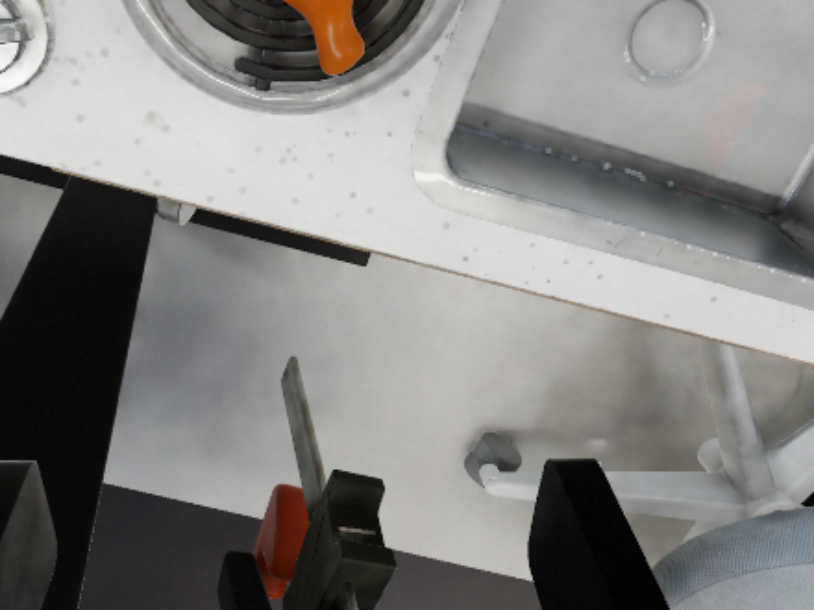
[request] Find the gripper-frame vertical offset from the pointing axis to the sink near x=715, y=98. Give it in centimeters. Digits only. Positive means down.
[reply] 4.9
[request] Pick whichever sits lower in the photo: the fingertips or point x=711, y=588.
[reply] Point x=711, y=588.
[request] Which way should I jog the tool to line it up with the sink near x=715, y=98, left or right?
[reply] right
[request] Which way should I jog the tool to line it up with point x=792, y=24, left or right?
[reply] right
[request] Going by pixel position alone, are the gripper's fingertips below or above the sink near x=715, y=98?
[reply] Below.
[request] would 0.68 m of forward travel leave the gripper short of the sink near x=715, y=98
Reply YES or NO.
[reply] NO.
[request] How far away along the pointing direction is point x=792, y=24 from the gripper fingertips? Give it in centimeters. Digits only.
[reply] 29.4
